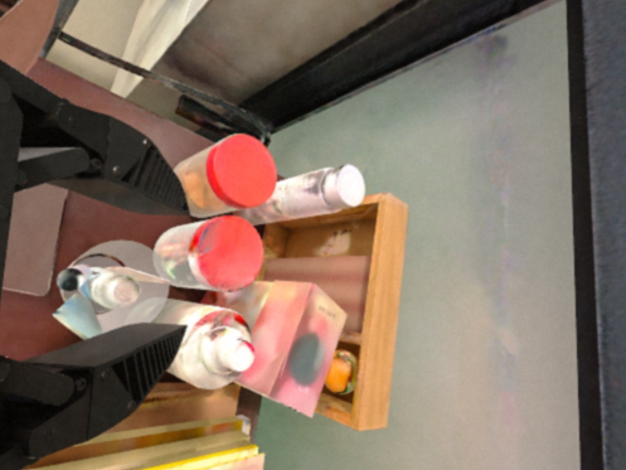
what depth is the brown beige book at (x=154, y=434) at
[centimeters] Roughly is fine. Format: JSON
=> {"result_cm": 28}
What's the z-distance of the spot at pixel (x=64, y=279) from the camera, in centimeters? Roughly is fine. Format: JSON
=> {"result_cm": 24}
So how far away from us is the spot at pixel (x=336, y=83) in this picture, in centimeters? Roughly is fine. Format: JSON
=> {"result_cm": 59}
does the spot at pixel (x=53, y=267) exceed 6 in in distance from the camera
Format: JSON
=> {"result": true}
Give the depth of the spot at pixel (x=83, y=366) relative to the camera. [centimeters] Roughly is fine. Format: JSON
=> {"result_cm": 11}
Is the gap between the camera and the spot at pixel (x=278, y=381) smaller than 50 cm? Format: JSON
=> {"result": true}
